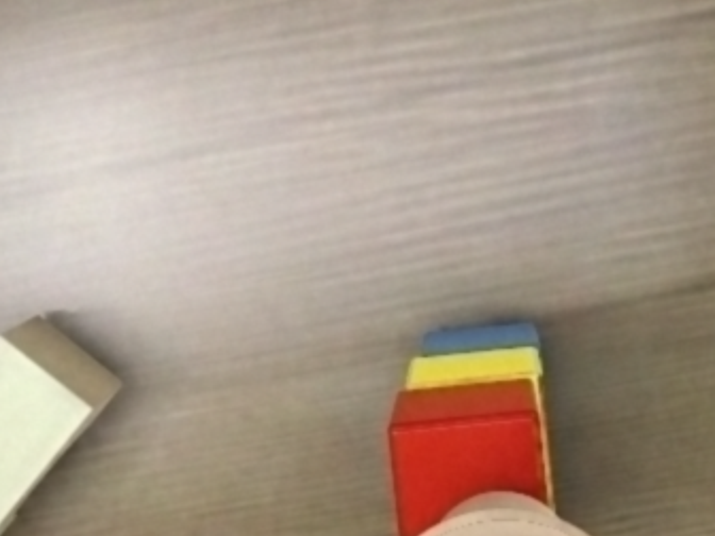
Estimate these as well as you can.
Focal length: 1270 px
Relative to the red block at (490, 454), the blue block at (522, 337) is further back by 0.07 m.
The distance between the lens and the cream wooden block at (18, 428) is 0.32 m.
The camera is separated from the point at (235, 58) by 0.33 m.
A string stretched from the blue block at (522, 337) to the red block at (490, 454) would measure 0.07 m.
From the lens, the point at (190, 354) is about 0.35 m away.
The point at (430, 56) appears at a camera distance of 0.33 m.
